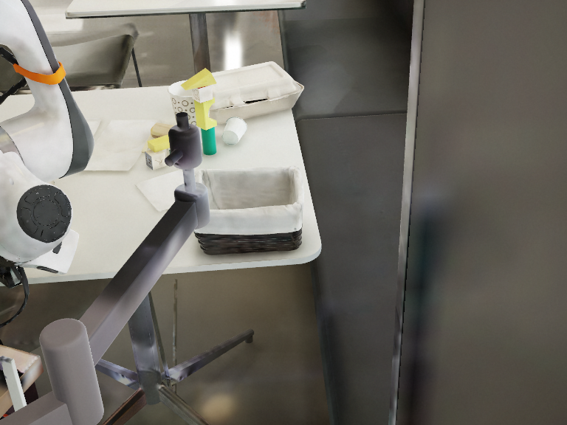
The segment joining the yellow block at pixel (165, 142) and point (270, 279) has a length of 3.2 feet.
Out of point (286, 57) and the small white container at pixel (232, 127), closest to the camera is the small white container at pixel (232, 127).
Measured from the camera, the green block at pixel (208, 148) is 5.0 feet away.
